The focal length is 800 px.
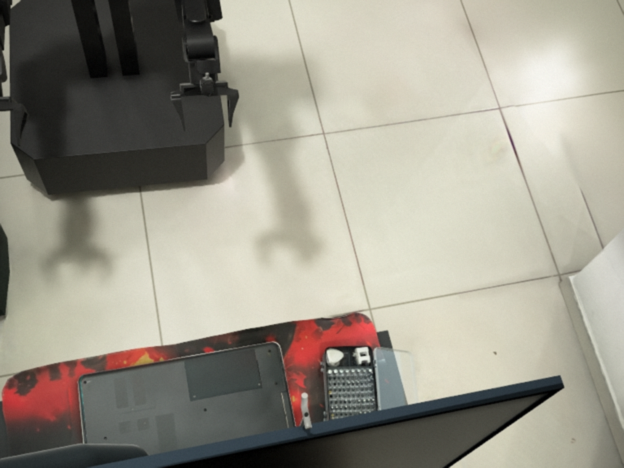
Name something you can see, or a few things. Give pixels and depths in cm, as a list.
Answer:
- black cover [217,373]: 150.0 cm

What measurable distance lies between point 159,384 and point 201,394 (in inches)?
3.10

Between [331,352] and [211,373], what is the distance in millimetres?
228

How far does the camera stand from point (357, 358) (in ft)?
4.979

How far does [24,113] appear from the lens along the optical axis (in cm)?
174.2

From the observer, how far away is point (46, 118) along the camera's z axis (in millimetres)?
2316

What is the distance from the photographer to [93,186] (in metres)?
2.441

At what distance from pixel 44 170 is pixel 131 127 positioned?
276mm

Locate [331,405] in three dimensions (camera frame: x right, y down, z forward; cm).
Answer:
(3.5, 31.6, 147.7)

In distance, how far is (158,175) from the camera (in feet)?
8.015

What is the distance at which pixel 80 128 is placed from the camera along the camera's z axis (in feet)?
7.583

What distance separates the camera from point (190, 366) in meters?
1.501

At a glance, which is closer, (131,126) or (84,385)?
(84,385)

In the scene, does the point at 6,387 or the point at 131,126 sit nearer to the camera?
the point at 6,387

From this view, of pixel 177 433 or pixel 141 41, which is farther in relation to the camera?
pixel 141 41

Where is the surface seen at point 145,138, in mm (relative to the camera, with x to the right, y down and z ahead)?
(-481, -275, 2318)

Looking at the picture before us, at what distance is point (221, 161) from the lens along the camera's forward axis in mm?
2528

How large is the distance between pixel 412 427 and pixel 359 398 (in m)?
0.656
